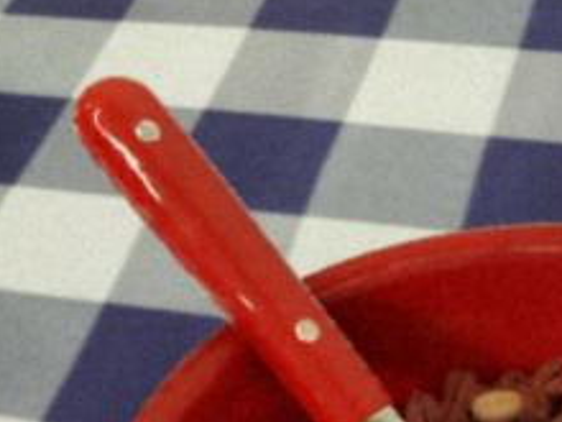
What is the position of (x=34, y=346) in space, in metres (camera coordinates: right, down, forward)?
(-0.060, 0.033, 0.428)

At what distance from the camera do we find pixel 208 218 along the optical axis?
0.342 m

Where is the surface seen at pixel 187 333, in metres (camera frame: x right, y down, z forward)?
(-0.022, 0.030, 0.428)

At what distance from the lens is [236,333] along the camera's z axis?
340mm

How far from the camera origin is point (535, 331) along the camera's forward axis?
363 millimetres

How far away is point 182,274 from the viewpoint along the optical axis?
0.446 metres

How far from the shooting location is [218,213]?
0.343 metres

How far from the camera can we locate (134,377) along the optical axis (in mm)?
417

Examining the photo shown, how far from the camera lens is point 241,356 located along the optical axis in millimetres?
339

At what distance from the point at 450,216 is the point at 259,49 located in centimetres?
10.0

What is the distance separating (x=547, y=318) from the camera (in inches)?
14.25

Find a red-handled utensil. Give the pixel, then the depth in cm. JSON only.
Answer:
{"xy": [187, 187], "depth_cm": 34.4}
